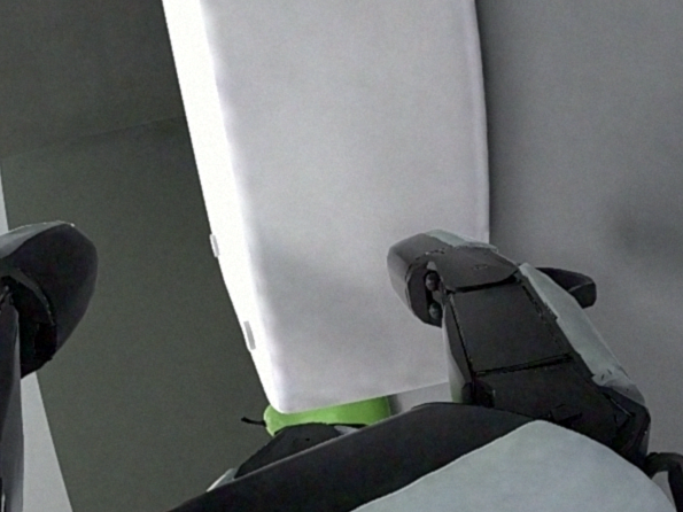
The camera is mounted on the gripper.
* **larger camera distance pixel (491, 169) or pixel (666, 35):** Pixel (491, 169).
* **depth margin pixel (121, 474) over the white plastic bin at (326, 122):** 914 millimeters.
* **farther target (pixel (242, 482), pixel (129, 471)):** Pixel (129, 471).
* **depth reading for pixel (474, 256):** 123 millimeters.
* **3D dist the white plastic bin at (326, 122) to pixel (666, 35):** 109 millimeters.
